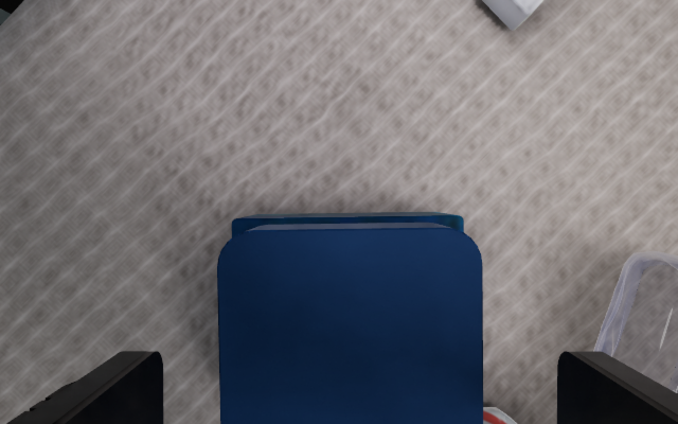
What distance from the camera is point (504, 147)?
16.9 cm

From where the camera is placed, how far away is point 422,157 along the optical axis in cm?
16.9

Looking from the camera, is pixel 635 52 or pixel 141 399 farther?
pixel 635 52

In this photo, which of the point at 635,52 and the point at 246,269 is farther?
the point at 635,52

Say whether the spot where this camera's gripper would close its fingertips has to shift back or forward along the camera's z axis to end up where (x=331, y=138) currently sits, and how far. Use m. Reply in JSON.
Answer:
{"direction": "forward", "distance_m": 0.067}

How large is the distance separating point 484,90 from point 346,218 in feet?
0.240

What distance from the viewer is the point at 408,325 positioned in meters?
0.112

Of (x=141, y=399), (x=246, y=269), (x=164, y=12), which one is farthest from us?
(x=164, y=12)

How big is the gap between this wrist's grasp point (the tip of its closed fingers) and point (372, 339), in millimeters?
14

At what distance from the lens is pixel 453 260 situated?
0.111 metres

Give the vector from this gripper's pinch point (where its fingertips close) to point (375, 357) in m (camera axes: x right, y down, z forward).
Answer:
(0.004, -0.004, 0.011)

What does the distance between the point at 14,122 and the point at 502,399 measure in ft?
0.644

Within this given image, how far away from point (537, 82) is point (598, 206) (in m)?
0.048

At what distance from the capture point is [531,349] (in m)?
0.171

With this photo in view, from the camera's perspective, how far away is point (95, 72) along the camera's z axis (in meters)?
0.167

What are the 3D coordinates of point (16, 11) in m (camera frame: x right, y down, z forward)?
(-0.111, -0.069, 0.168)

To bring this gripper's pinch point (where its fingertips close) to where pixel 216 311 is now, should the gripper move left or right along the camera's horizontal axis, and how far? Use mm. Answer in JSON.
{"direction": "left", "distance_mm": 47}

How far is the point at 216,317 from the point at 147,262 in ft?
0.101

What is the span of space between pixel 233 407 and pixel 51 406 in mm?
50

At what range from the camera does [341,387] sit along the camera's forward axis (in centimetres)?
11.2

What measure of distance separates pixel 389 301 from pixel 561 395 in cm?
3.9

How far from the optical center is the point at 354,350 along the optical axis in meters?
0.112

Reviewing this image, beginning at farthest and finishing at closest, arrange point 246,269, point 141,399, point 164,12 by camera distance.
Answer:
point 164,12
point 246,269
point 141,399

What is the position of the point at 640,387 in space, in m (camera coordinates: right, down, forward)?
(0.047, 0.027, 0.075)

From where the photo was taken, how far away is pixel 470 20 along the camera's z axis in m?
0.167

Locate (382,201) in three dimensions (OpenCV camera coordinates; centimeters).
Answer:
(1.5, -0.3, 16.9)

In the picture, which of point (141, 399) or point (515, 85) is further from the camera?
point (515, 85)
